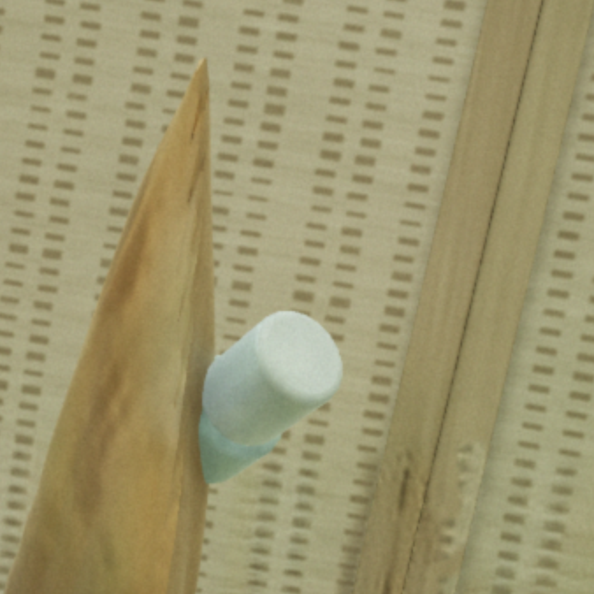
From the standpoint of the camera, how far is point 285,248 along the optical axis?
73.9cm

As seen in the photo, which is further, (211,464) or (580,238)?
(580,238)

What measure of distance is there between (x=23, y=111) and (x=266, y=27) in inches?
6.38

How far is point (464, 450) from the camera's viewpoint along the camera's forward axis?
2.386 feet

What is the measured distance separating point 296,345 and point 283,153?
560mm

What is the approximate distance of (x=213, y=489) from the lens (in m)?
0.749

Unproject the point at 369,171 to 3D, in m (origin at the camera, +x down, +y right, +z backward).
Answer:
(-0.078, 0.045, -0.732)

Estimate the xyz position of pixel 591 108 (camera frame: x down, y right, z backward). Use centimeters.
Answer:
(-11.3, 17.7, -71.4)

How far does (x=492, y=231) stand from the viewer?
72.2 centimetres

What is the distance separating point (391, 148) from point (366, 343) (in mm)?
122

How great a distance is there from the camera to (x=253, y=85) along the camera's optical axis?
29.00 inches

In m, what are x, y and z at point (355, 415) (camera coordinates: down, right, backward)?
(0.075, 0.037, -0.739)

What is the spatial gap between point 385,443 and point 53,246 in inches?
9.70

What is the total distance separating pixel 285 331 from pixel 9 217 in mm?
599

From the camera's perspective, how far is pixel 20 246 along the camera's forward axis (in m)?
0.753

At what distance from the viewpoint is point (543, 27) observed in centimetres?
71.4

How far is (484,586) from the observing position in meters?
0.730

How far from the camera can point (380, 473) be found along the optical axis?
73.4cm

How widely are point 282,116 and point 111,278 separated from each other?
54.3cm

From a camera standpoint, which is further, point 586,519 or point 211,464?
point 586,519
